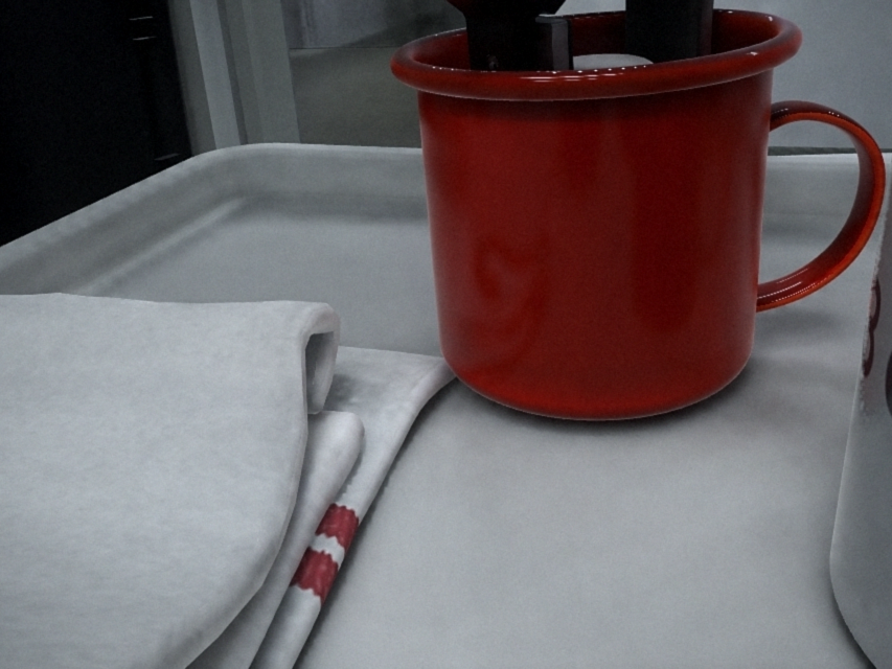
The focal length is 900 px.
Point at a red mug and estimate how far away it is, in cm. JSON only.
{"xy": [607, 276], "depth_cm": 18.7}
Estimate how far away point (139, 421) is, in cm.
17.3
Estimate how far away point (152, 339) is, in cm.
19.2
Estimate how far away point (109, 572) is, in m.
0.128
